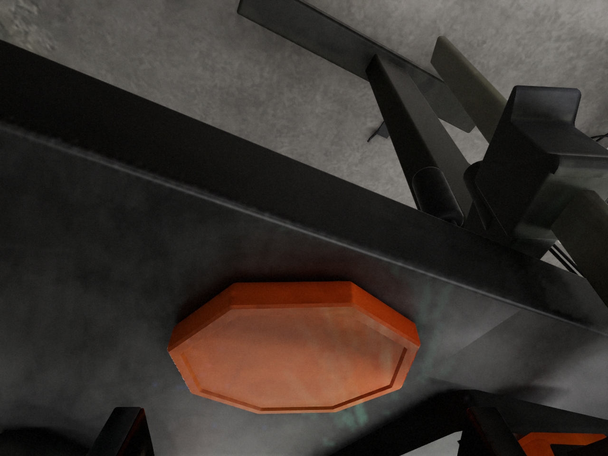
Q: hmm, the surface at column 158, row 383... left of my hand or right?
A: left
Q: What left-right shift would put the TCP in line with the surface at column 535, row 224 (mm)?
A: right 80 mm
Q: Estimate how much forward motion is left before the fingertips draw even with the surface at column 535, row 224. Give it in mm.
A: about 40 mm
Q: What is the depth value of the surface at column 438, row 175 (mm)?
A: about 230 mm
